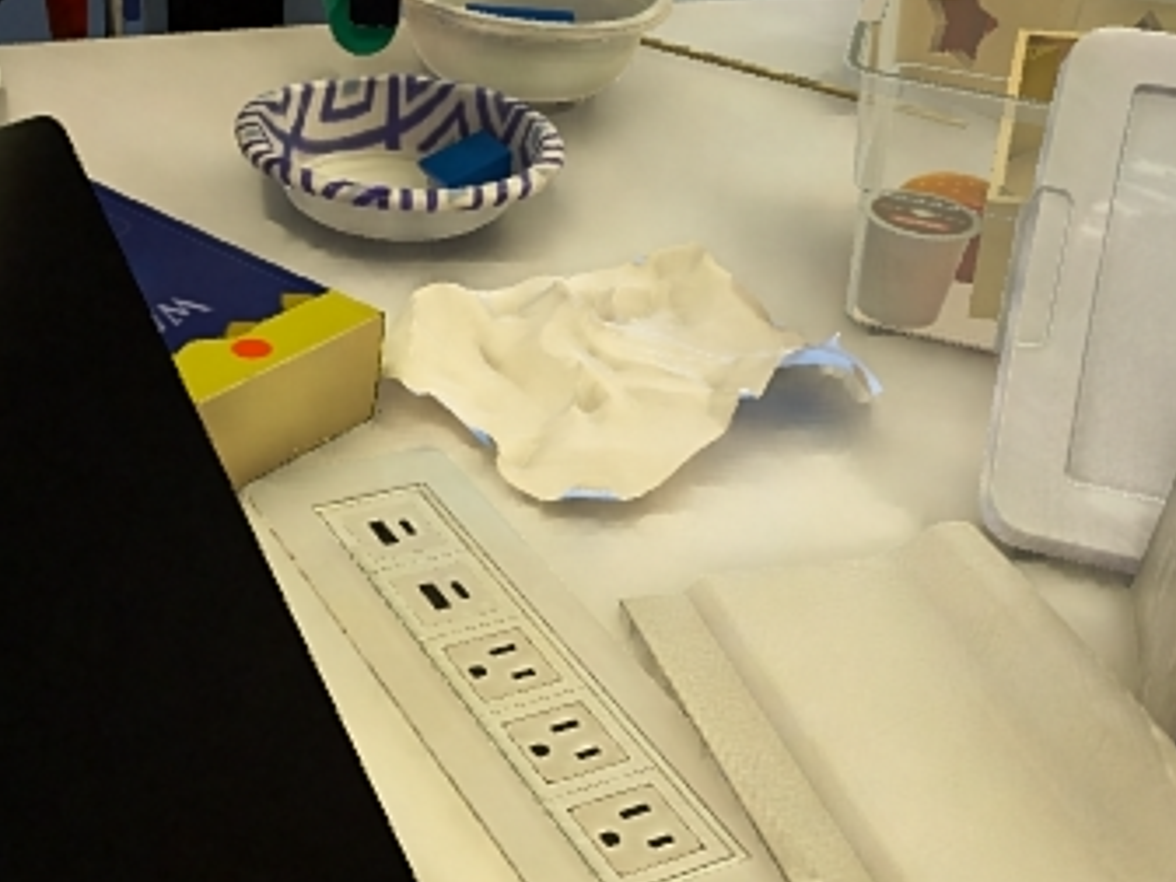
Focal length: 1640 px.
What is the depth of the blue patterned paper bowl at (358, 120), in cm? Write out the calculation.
True size ≈ 14.3 cm
Opposite edges: (245, 157), (563, 157)
Size in pixels = 563 - 245 = 318 px
Distance from the camera = focal length · true size / size in pixels = 1640 · 14.3 / 318 = 73.7 cm
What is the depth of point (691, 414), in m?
0.601
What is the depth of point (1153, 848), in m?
0.439
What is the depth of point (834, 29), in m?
1.044
